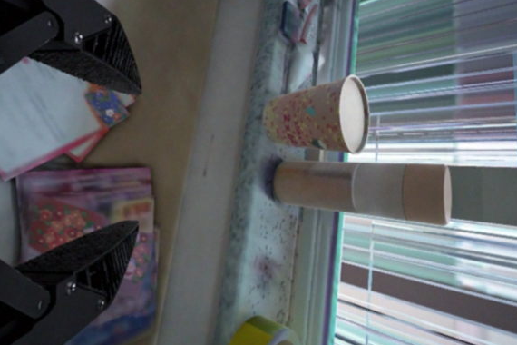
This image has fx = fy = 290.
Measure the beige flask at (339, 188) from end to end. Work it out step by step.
Physical size: about 16.1 cm
Edges: (273, 184), (402, 192)
Size in pixels = sqrt((402 - 273)^2 + (192 - 184)^2) = 129 px
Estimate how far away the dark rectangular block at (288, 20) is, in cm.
42.1
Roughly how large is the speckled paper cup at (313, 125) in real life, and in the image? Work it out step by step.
Physical size: about 13.5 cm
Edges: (269, 139), (368, 110)
Size in pixels = sqrt((368 - 269)^2 + (139 - 110)^2) = 103 px
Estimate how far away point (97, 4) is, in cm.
12.4
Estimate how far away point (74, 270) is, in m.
0.11
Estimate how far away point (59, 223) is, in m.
0.34
